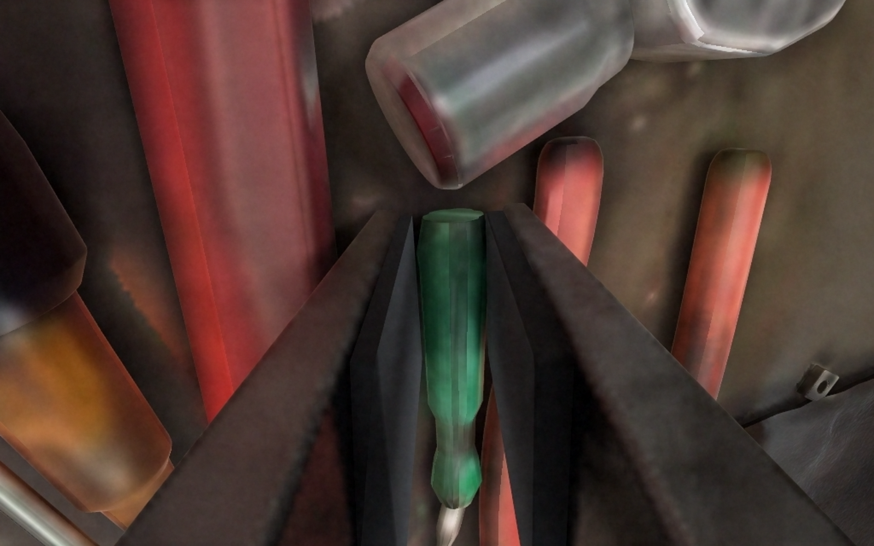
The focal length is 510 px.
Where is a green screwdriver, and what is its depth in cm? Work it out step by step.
Location: (457, 483)
Edge pixels: (426, 377), (483, 376)
Size in the image = sqrt((483 - 426)**2 + (377 - 376)**2) = 57 px
Real size ~ 1.1 cm
Distance = focal length * real size / size in the image = 510 * 1.1 / 57 = 9.8 cm
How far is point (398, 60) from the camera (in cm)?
6.4
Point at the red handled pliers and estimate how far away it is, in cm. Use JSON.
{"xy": [741, 222], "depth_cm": 10.1}
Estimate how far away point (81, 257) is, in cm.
6.7
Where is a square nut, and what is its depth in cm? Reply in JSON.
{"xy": [818, 376], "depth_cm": 14.0}
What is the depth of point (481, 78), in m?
0.06
